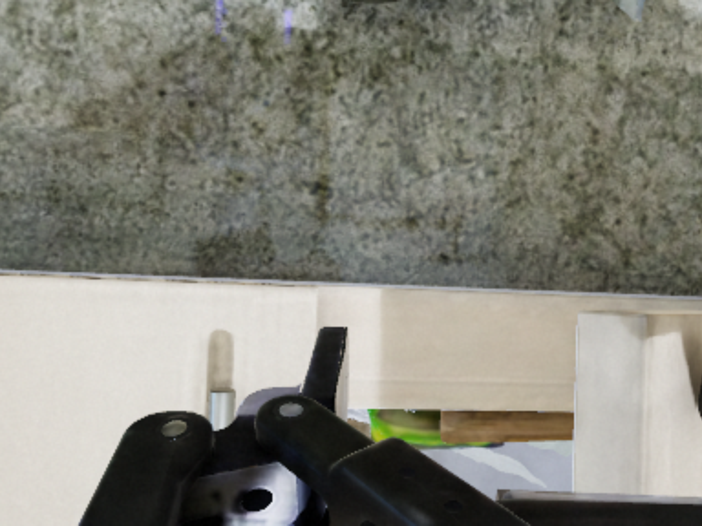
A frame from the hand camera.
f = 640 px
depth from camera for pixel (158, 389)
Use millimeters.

326

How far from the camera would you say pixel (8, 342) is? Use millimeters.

320

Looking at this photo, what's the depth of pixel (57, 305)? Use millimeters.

323

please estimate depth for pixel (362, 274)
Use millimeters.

628

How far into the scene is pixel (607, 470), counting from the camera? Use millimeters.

147

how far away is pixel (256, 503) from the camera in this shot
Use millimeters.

109

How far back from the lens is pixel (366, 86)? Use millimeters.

632

